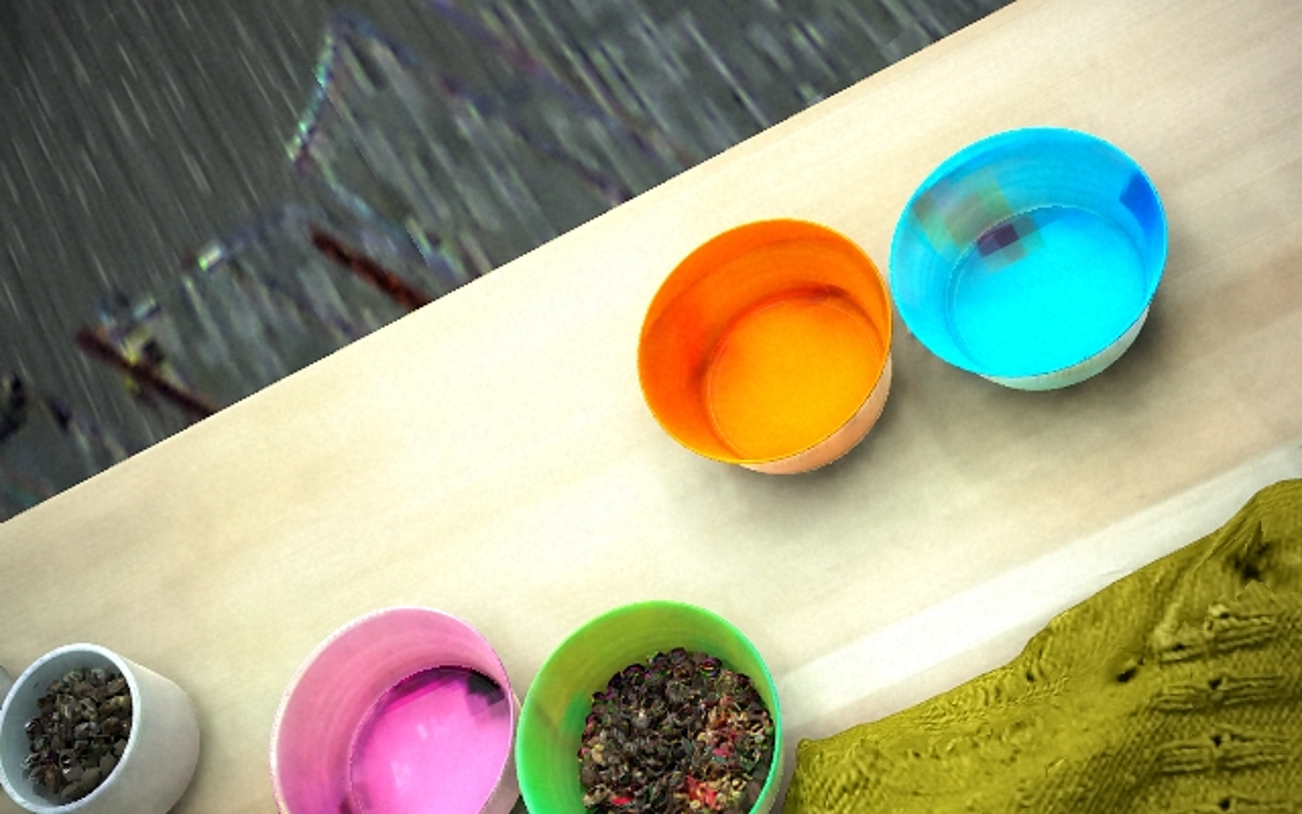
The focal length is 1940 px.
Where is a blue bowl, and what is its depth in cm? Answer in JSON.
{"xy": [1030, 241], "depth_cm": 87.7}
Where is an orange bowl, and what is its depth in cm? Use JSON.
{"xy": [788, 342], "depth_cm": 90.3}
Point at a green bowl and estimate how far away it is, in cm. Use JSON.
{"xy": [593, 644], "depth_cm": 84.0}
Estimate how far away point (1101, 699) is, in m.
0.749
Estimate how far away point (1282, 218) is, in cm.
84.2
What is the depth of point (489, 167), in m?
2.248
